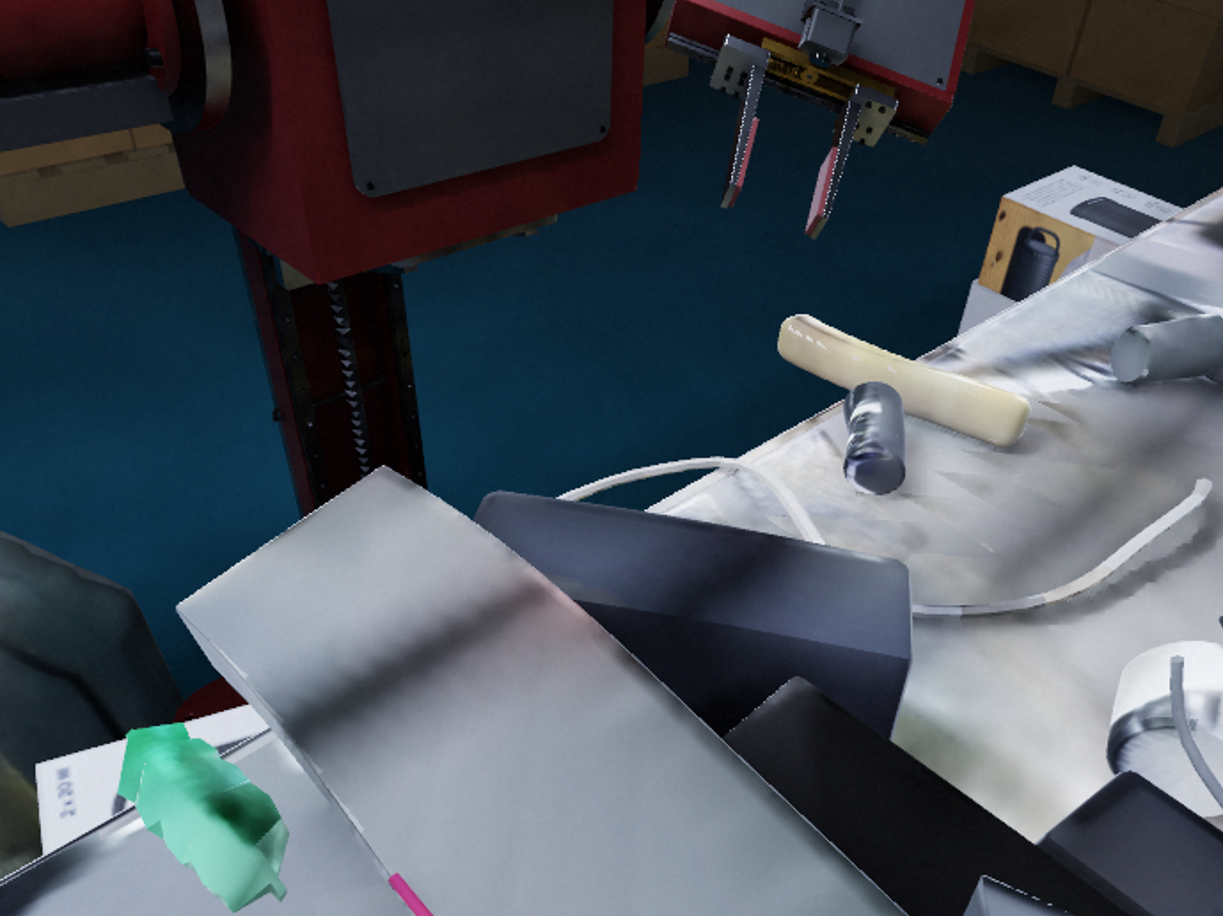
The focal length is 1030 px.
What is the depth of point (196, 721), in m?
0.74
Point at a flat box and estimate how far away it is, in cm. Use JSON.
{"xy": [370, 677], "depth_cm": 24.7}
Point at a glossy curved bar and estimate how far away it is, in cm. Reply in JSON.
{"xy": [922, 391], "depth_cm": 50.9}
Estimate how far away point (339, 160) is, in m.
0.68
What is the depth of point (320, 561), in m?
0.28
